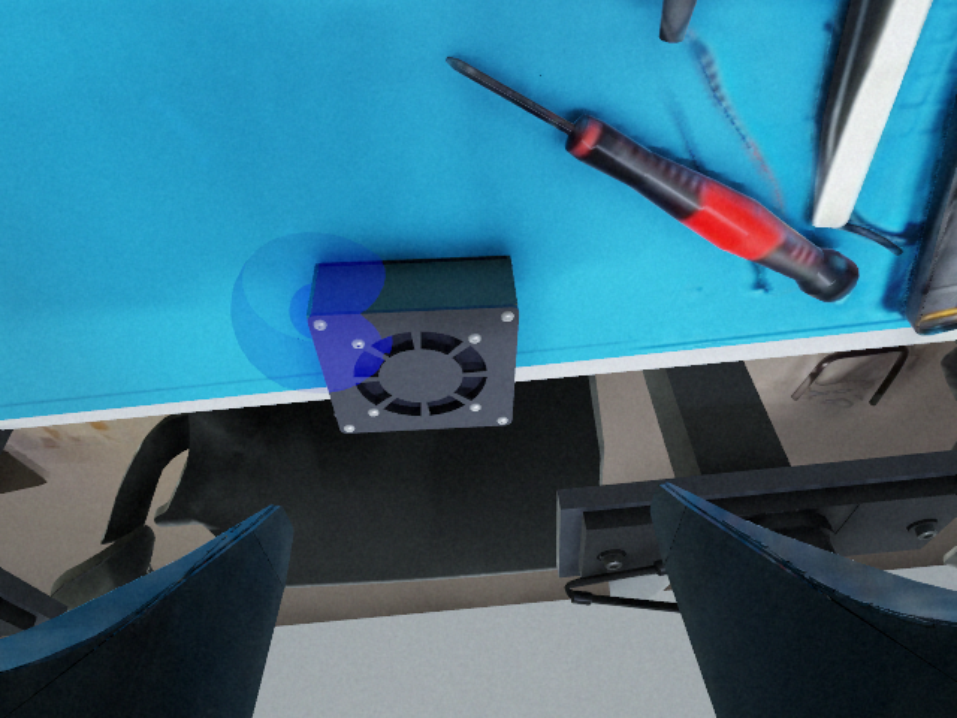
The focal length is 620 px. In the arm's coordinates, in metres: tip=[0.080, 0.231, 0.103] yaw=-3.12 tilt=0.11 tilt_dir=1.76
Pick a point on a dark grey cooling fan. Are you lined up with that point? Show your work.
Dark grey cooling fan: at (382, 332)
Spot straight below the gripper: (455, 252)
Offset right in the picture ~ -0.023 m
Offset up in the picture ~ -0.009 m
Picture right, in the arm's axes = (cos(yaw), sin(yaw)) = (cos(-3.12), sin(-3.12)) = (-1.000, -0.022)
Picture up, in the arm's axes = (-sin(yaw), cos(yaw)) = (0.022, -1.000)
Move = offset right * picture right + offset up * picture up = -0.023 * (-1.000, -0.022) + (-0.009) * (0.022, -1.000) = (0.023, 0.010) m
New position = tip + move = (0.080, 0.231) + (0.023, 0.010) = (0.103, 0.241) m
Distance to move = sqrt(0.023**2 + 0.010**2) = 0.025 m
Lined up (within 0.02 m)? 0.025 >= 0.02, so no
